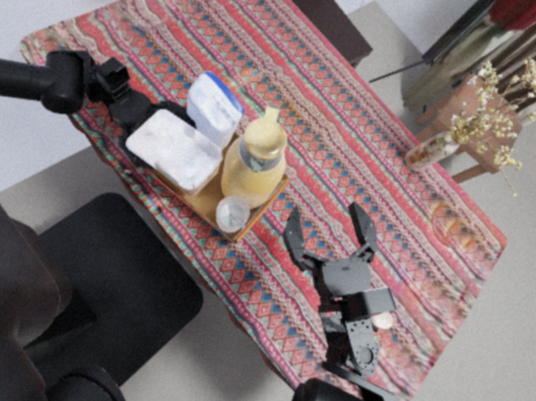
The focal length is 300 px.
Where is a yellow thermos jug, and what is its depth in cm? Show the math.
Pixel: (244, 172)
Opposite edges: (224, 162), (277, 184)
Apparent size = √((277 - 224)² + (184 - 162)²) = 57 px
Real size ≈ 12.1 cm
Distance from the camera = focal length × real size / apparent size = 300 × 12.1 / 57 = 63.7 cm
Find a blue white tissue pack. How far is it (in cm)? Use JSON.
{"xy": [211, 92], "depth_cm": 60.1}
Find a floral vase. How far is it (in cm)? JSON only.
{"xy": [441, 143], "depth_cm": 81.2}
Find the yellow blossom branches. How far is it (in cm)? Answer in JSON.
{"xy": [474, 121], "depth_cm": 75.2}
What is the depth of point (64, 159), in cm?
141.6
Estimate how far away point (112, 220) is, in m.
1.09
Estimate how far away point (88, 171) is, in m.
1.43
